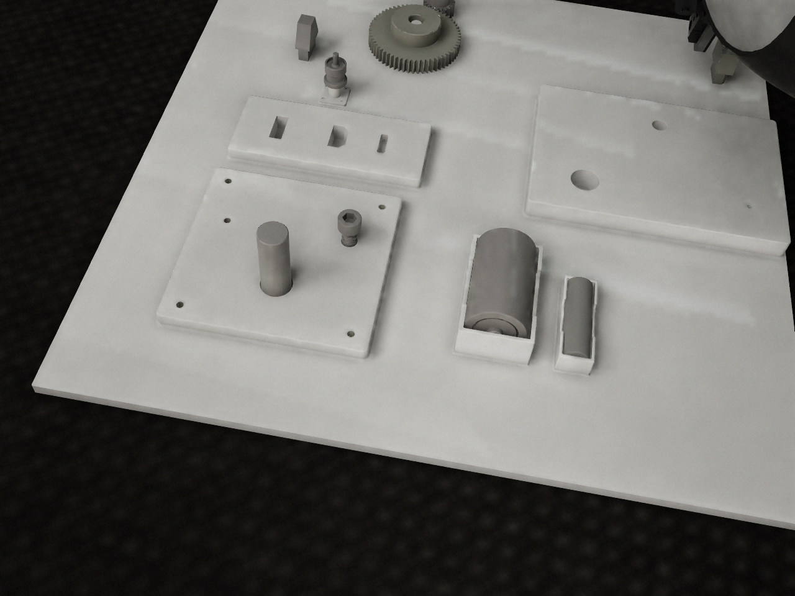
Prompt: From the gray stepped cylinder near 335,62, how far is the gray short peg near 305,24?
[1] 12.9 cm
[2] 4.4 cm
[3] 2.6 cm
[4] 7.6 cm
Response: 2

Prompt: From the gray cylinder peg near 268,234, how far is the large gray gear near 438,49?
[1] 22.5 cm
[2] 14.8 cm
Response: 1

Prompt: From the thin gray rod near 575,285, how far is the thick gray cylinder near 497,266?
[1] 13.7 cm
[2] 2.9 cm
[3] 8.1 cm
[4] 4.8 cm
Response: 4

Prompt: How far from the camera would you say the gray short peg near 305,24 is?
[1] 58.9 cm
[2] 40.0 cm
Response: 1

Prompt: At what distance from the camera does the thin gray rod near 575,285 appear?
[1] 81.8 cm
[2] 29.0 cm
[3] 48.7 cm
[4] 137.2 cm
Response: 3

